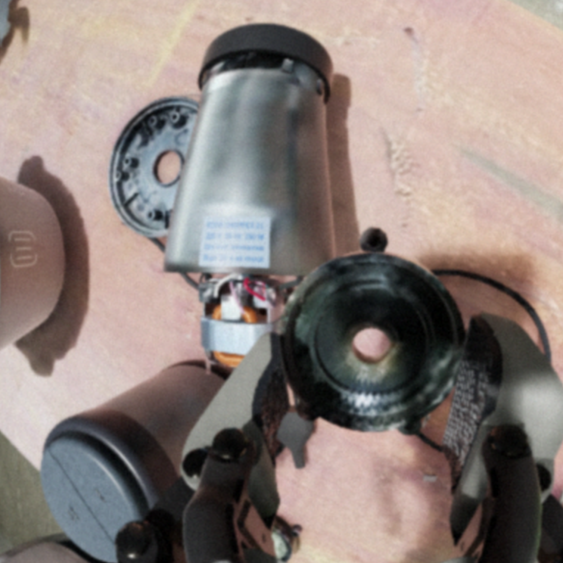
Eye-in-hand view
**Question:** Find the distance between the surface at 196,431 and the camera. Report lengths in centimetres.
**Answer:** Looks like 9.5 cm.

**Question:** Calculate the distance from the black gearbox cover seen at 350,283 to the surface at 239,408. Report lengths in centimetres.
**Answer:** Roughly 5.0 cm.

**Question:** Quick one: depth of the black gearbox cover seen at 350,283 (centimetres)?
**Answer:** The black gearbox cover seen at 350,283 sits about 12.1 cm away.

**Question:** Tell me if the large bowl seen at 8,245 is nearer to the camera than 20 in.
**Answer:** Yep.

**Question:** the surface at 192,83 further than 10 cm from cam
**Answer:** Yep.

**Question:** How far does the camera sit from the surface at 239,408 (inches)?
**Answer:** Looks like 3.9 in.

